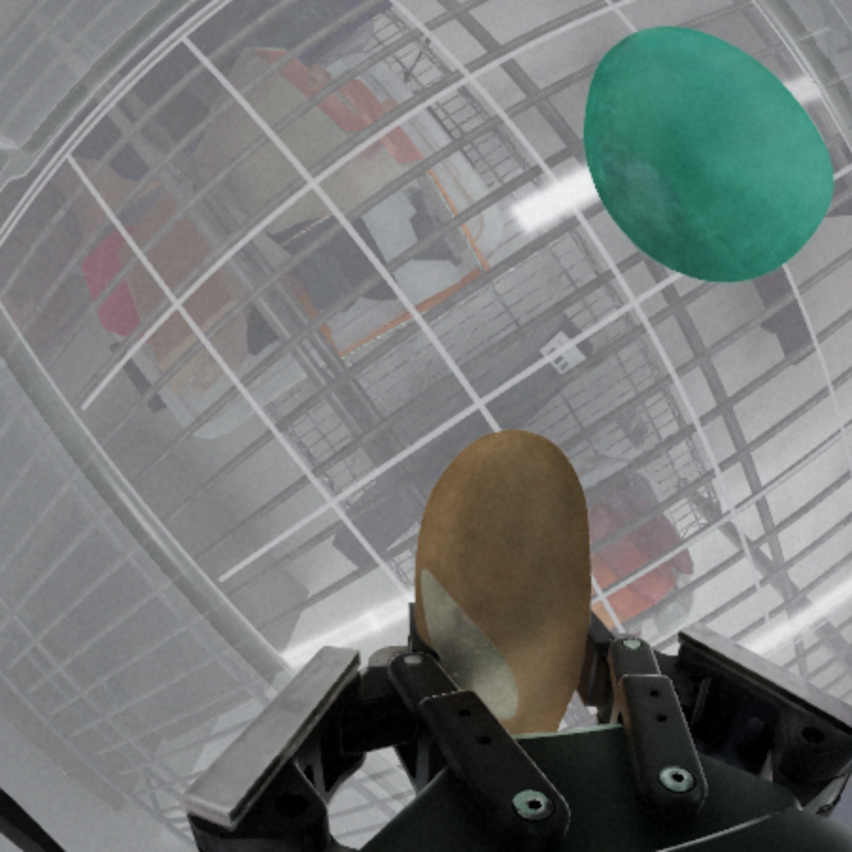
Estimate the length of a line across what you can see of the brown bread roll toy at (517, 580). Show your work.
True size ≈ 4.8 cm
Edges: (414, 580), (592, 580)
Apparent size = 592 - 414 = 178 px
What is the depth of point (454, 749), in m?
0.084
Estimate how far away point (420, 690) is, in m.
0.109
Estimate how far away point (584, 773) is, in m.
0.080
